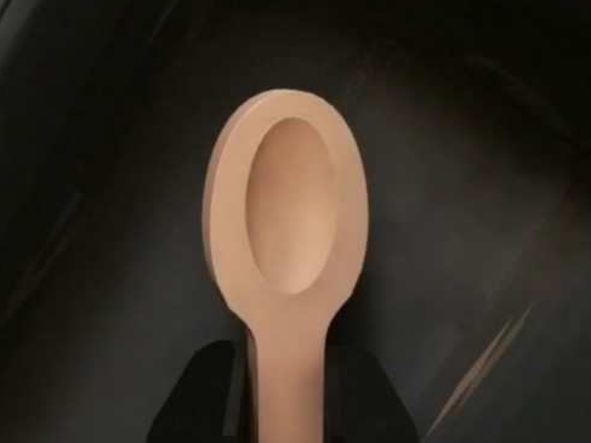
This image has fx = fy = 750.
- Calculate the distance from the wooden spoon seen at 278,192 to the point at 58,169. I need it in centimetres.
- Going straight from the wooden spoon seen at 278,192 to the point at 58,169 covers 6.6 cm.
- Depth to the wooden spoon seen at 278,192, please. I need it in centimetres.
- Measured from the camera, the wooden spoon seen at 278,192 is 15.9 cm away.
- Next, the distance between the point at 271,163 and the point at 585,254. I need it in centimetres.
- The segment joining the point at 271,163 and the point at 585,254 has a length of 9.9 cm.
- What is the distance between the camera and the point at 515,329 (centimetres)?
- The point at 515,329 appears at a camera distance of 21.3 cm.
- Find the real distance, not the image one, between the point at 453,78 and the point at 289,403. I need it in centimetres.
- The point at 289,403 lies at a distance from the point at 453,78 of about 9.3 cm.
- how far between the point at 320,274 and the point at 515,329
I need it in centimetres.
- The Euclidean distance from the point at 320,274 to the point at 515,329 measures 7.9 cm.
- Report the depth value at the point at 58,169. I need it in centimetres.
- The picture puts the point at 58,169 at a depth of 19.1 cm.
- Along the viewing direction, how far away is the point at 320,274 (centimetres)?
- Along the camera's viewing axis, the point at 320,274 is 16.2 cm out.
